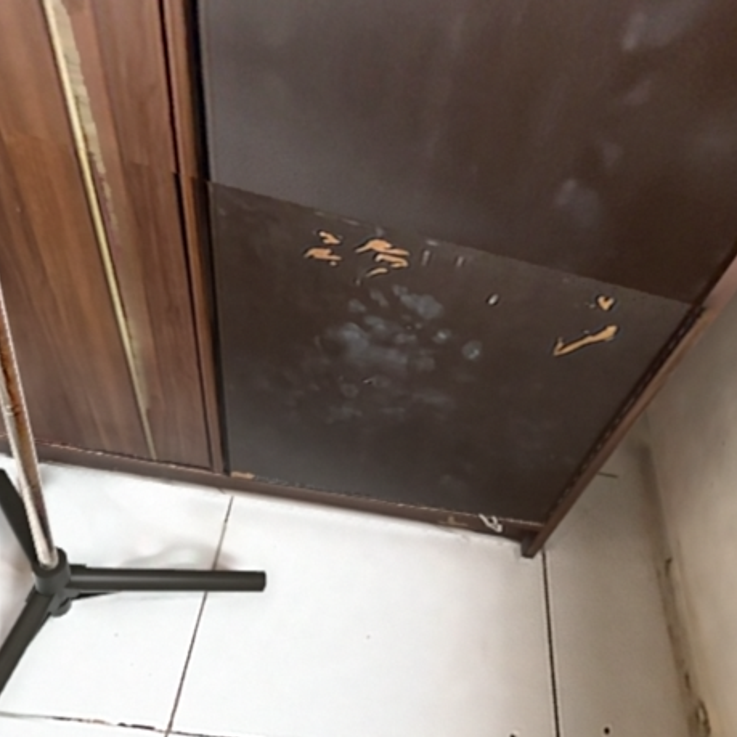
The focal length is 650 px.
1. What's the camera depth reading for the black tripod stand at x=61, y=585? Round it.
69 centimetres
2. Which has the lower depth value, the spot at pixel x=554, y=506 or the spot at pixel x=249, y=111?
The spot at pixel x=249, y=111
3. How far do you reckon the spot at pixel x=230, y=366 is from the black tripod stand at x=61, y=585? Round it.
28 centimetres
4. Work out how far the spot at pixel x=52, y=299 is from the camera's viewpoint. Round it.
57 centimetres
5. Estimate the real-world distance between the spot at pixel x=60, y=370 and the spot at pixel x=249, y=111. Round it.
39 centimetres
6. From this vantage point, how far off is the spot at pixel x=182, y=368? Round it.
63 centimetres
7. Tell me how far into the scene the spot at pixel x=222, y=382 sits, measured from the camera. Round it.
64 centimetres
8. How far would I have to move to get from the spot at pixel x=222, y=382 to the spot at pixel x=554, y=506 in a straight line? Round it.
39 centimetres
